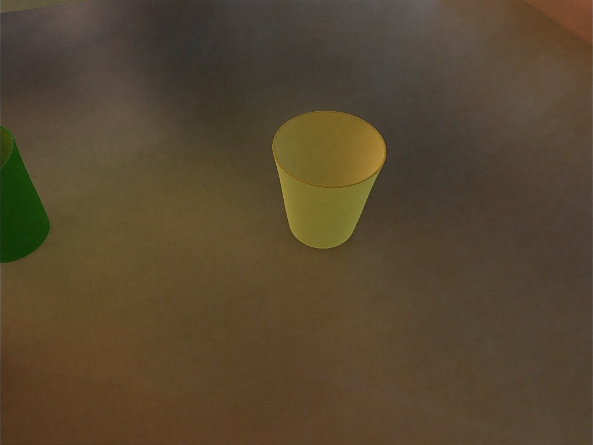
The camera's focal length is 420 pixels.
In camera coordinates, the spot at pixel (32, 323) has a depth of 293 millimeters.
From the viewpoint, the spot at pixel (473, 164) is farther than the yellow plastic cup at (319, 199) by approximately 123 millimeters.
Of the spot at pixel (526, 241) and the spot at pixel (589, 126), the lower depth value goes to the spot at pixel (526, 241).
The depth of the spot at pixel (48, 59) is 499 millimeters.
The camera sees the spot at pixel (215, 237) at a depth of 341 millimeters.
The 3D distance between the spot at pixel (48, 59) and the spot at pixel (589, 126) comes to 604 millimeters.
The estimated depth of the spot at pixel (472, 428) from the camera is 255 millimeters.
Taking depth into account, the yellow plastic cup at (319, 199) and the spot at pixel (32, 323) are 215 millimeters apart.
